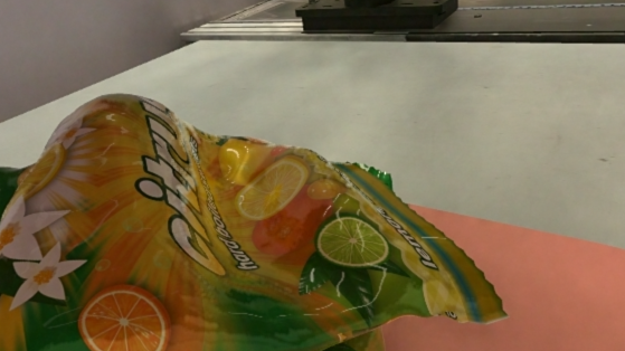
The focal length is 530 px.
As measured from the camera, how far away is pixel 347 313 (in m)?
0.124

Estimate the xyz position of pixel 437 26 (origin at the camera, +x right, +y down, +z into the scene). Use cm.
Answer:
(15.1, -18.1, 64.7)

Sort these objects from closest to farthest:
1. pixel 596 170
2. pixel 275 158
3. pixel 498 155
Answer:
pixel 275 158
pixel 596 170
pixel 498 155

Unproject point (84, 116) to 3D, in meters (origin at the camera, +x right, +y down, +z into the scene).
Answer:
(-0.069, -0.018, 0.156)

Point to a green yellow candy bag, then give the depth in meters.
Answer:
[173,252], 0.118 meters

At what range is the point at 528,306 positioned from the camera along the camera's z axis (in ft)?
0.580

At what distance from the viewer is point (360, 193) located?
0.157m

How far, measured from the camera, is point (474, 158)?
33.7 centimetres

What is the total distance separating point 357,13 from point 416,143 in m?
0.354

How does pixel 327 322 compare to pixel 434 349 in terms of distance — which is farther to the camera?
pixel 434 349

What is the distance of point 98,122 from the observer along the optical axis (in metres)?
0.153

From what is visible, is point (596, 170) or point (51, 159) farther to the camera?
point (596, 170)

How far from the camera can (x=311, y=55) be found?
0.604 m

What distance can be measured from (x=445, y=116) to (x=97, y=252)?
1.076 feet

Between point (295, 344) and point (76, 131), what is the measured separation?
3.51 inches

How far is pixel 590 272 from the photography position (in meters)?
0.188

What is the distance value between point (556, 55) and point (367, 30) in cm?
24.5

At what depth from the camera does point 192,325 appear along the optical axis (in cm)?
10.5
